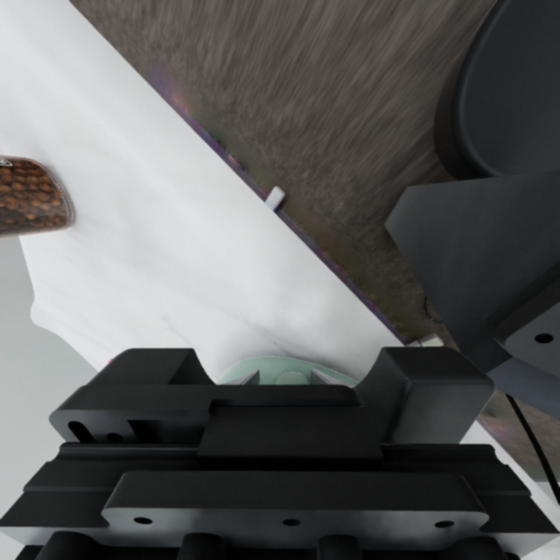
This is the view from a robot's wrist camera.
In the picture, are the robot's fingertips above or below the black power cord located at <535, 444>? above
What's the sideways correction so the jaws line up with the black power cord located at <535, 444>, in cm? right 31.8 centimeters
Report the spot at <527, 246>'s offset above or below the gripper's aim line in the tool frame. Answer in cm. up 9.6 centimeters
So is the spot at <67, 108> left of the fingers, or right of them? left
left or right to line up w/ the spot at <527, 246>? right
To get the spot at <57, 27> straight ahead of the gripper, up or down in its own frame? up
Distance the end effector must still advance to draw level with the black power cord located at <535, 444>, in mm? 26 millimeters
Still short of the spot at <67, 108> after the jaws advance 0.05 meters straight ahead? yes
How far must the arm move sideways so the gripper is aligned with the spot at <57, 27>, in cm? left 19.0 centimeters
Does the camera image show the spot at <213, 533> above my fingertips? no
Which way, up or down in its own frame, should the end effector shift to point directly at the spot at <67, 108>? up
